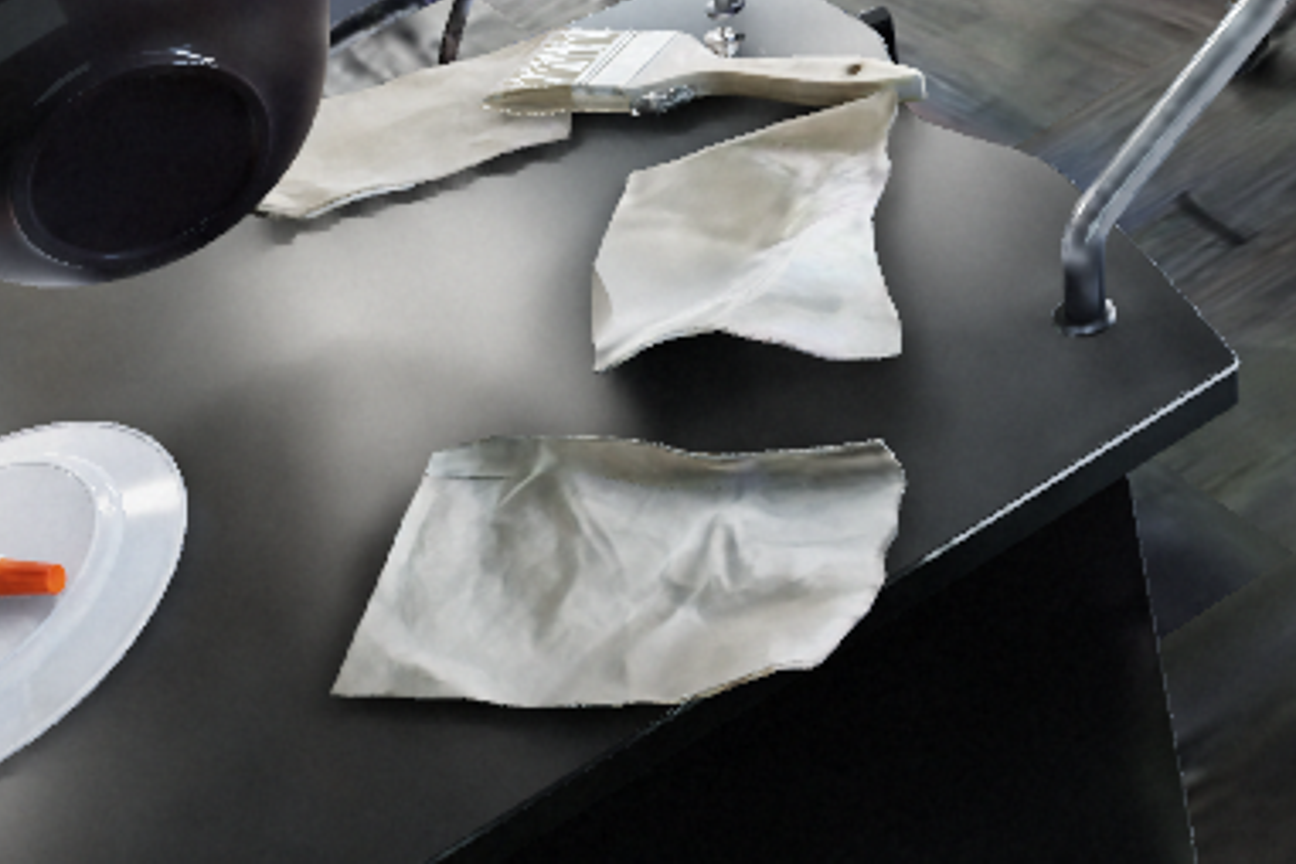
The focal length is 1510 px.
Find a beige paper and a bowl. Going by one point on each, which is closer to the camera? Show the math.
Beige paper: pixel (790, 229), depth ≈ 56.1 cm
Bowl: pixel (69, 79), depth ≈ 49.9 cm
Compare the depths: 49.9 < 56.1
Closer: bowl
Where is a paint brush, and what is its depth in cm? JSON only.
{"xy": [620, 59], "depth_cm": 68.2}
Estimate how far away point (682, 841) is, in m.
0.529
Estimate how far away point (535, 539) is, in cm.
49.3
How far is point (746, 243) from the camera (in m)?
0.569
